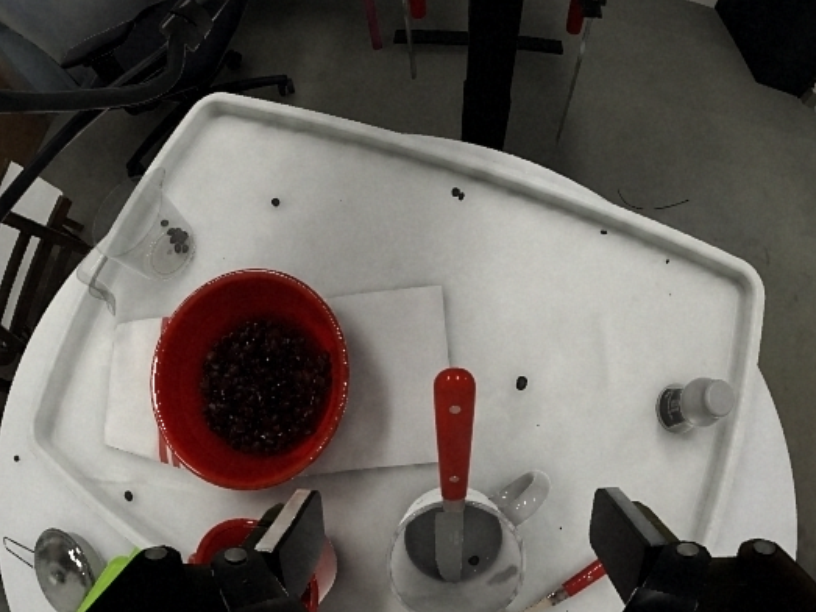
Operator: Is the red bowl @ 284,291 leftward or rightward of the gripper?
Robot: left
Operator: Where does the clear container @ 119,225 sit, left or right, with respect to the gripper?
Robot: left
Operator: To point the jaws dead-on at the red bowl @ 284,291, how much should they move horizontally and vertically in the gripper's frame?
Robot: left: 5.0 inches, up: 2.7 inches
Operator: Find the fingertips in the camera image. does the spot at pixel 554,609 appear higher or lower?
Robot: lower
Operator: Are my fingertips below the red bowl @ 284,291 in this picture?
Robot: yes
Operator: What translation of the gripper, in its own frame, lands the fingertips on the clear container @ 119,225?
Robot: left: 12.5 inches, up: 5.3 inches, forward: 8.3 inches
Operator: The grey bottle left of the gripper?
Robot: no
